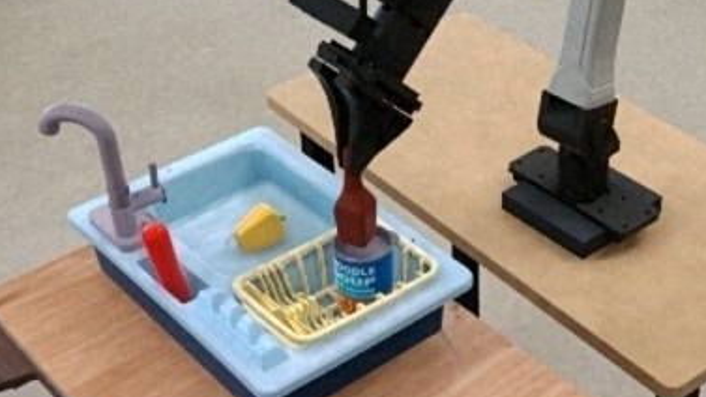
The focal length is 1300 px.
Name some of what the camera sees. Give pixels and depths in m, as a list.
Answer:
- yellow dish rack (261,309): 1.301 m
- grey faucet spout (49,117): 1.354 m
- yellow bell pepper (268,220): 1.468 m
- red sausage (167,255): 1.323 m
- brown sauce bottle (356,197): 1.281 m

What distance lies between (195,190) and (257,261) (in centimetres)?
13.2

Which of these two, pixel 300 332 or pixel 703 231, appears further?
pixel 703 231

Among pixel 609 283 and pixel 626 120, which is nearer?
pixel 609 283

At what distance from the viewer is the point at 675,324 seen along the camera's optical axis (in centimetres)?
142.5

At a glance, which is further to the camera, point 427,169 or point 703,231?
point 427,169

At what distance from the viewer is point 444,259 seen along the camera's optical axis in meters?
1.365

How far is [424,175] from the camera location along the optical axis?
1.689 m

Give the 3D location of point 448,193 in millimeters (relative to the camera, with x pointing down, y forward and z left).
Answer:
(-6, 1652, -122)

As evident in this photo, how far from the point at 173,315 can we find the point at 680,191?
2.229ft

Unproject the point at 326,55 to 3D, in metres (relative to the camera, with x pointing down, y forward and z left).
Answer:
(-0.133, 1.209, 0.024)

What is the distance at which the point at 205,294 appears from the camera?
131.1cm

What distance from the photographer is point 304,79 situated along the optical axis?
1.904 m

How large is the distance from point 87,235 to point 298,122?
1.516 ft

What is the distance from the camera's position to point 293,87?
1.889 m

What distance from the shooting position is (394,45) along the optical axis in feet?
3.955

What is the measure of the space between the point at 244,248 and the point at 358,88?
0.350 m

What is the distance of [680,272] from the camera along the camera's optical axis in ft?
4.913
